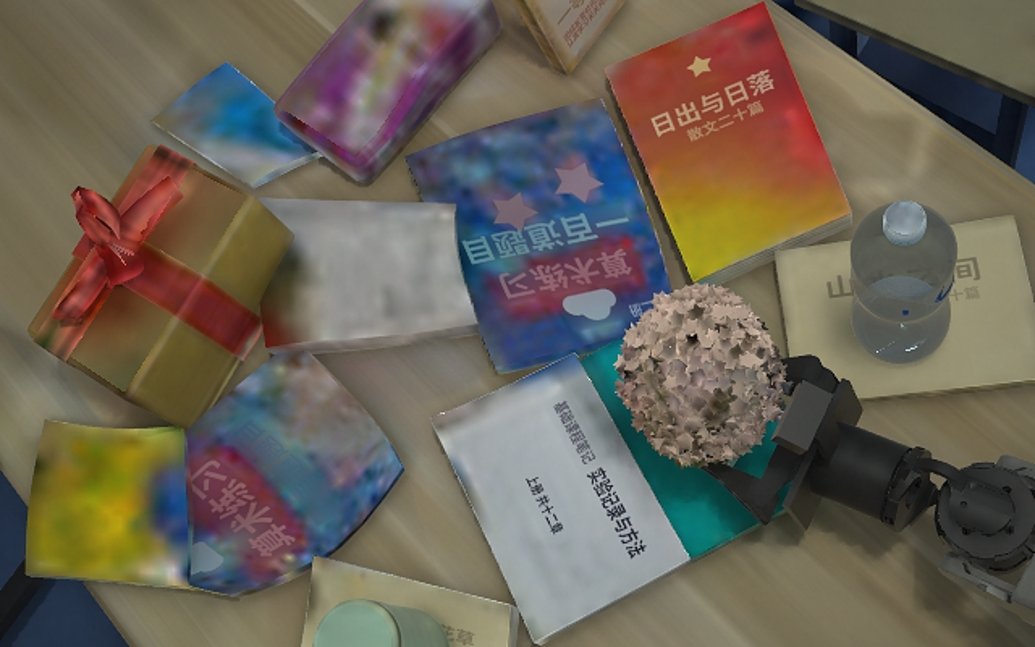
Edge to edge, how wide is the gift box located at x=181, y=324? about 177 millimeters
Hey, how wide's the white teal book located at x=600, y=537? about 138 millimeters
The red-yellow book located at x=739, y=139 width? about 148 millimeters
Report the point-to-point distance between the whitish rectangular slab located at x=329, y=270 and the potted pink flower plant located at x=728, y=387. about 428 millimeters
